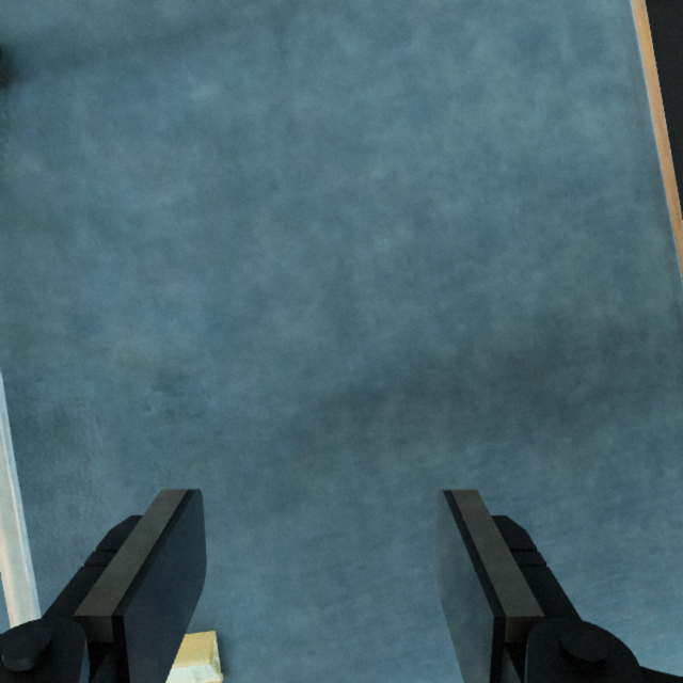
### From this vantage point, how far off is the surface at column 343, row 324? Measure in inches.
8.1 inches

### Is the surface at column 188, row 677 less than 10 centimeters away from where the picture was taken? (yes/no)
No

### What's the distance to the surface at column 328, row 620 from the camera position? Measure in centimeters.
22.4 centimeters

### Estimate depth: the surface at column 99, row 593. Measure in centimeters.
7.3 centimeters

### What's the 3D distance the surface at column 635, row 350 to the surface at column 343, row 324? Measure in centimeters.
11.4 centimeters

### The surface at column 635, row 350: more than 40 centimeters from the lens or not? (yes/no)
No

